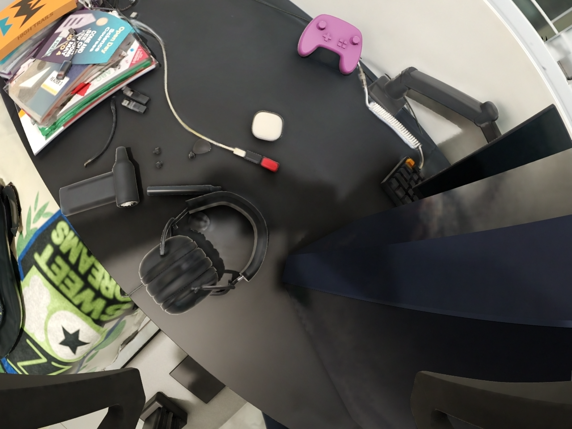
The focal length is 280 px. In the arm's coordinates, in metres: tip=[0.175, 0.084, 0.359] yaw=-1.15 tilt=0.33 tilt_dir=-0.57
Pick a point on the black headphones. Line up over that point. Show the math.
Black headphones: pixel (169, 280)
Spot straight below the gripper: (219, 287)
Gap right in the picture ≈ -0.072 m
Gap up in the picture ≈ 0.016 m
Picture right, in the arm's axes = (cos(yaw), sin(yaw)) = (cos(-1.15), sin(-1.15)) = (0.408, -0.913)
Picture up, in the arm's axes = (-sin(yaw), cos(yaw)) = (0.913, 0.408)
Move = gap right * picture right + gap up * picture up = -0.072 * (0.408, -0.913) + 0.016 * (0.913, 0.408) = (-0.015, 0.072) m
New position = tip + move = (0.175, 0.084) + (-0.015, 0.072) = (0.160, 0.156) m
Length of the move = sqrt((-0.015)^2 + 0.072^2) = 0.074 m
Lined up to begin with (within 0.02 m)? 0.074 >= 0.02, so no
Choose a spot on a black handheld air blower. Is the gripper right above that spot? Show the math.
Black handheld air blower: pixel (125, 192)
Spot straight below the gripper: (219, 287)
Gap right in the picture ≈ -0.160 m
Gap up in the picture ≈ 0.146 m
Picture right, in the arm's axes = (cos(yaw), sin(yaw)) = (cos(-1.15), sin(-1.15)) = (0.408, -0.913)
Picture up, in the arm's axes = (-sin(yaw), cos(yaw)) = (0.913, 0.408)
Move = gap right * picture right + gap up * picture up = -0.160 * (0.408, -0.913) + 0.146 * (0.913, 0.408) = (0.068, 0.206) m
New position = tip + move = (0.175, 0.084) + (0.068, 0.206) = (0.243, 0.290) m
Length of the move = sqrt(0.068^2 + 0.206^2) = 0.217 m
Lined up (within 0.02 m)? 0.217 >= 0.02, so no
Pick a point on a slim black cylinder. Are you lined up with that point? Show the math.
Slim black cylinder: pixel (181, 191)
Spot straight below the gripper: (219, 287)
Gap right in the picture ≈ -0.069 m
Gap up in the picture ≈ 0.158 m
Picture right, in the arm's axes = (cos(yaw), sin(yaw)) = (cos(-1.15), sin(-1.15)) = (0.408, -0.913)
Picture up, in the arm's axes = (-sin(yaw), cos(yaw)) = (0.913, 0.408)
Move = gap right * picture right + gap up * picture up = -0.069 * (0.408, -0.913) + 0.158 * (0.913, 0.408) = (0.116, 0.127) m
New position = tip + move = (0.175, 0.084) + (0.116, 0.127) = (0.291, 0.211) m
Length of the move = sqrt(0.116^2 + 0.127^2) = 0.172 m
Lined up (within 0.02 m)? 0.172 >= 0.02, so no
